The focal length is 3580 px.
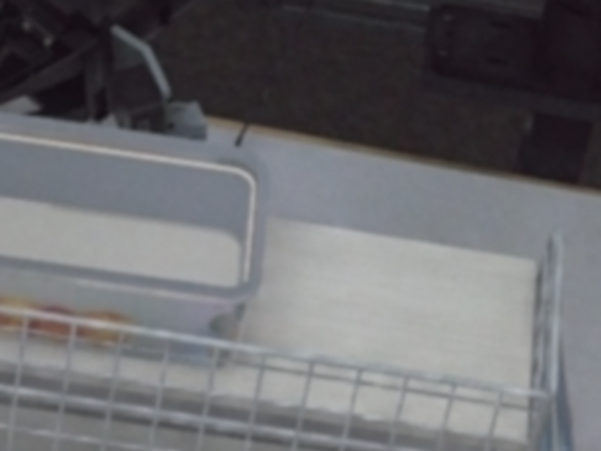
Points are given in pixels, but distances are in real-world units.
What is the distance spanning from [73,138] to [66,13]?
0.859ft

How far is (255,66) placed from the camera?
132.91 inches

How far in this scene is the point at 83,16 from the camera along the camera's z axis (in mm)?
2229

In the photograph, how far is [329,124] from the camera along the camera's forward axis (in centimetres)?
333.0

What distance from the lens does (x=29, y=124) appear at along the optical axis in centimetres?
197.3

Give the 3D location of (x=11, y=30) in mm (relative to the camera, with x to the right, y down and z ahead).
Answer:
(-182, -122, 2252)

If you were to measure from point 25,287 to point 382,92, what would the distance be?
4.927ft

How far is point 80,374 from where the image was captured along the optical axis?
6.259ft

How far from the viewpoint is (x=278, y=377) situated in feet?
6.365

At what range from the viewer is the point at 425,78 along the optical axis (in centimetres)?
246.4

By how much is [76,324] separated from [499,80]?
2.156 ft

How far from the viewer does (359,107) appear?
335.5cm

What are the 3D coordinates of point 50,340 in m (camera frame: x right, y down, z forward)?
(-0.134, 0.062, 1.925)

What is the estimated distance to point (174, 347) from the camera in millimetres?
1924

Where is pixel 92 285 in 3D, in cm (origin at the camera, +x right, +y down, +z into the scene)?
(-11.0, 3.2, 188.9)
